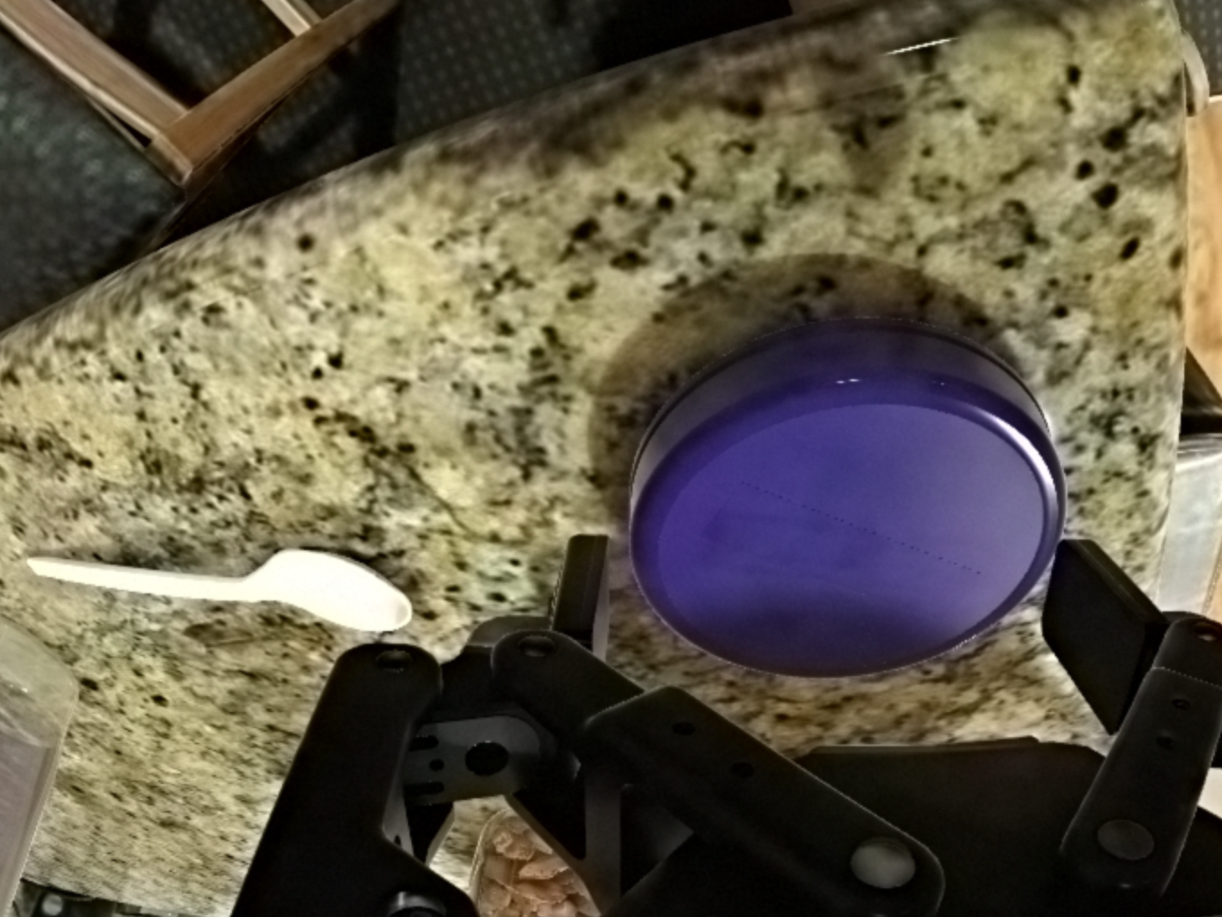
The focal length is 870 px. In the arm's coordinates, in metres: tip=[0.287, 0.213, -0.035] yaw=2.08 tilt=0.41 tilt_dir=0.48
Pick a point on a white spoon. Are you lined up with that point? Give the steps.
White spoon: pixel (365, 590)
Where the gripper would land: (816, 459)
Error right in the image ≈ -0.127 m
Error up in the image ≈ -0.077 m
Image right, in the arm's axes = (cos(yaw), sin(yaw)) = (cos(2.08), sin(2.08)) = (-0.487, 0.873)
Image up, in the arm's axes = (-sin(yaw), cos(yaw)) = (-0.873, -0.487)
Move = error right · image right + error up · image up = -0.127 · (-0.487, 0.873) + (-0.077) · (-0.873, -0.487) = (0.129, -0.073) m
Goal = tip + move = (0.287, 0.213) + (0.129, -0.073) = (0.416, 0.140) m
Length of the move = √(0.129² + (-0.073)²) = 0.148 m
Lined up (within 0.02 m)? 0.148 ≥ 0.02, so no
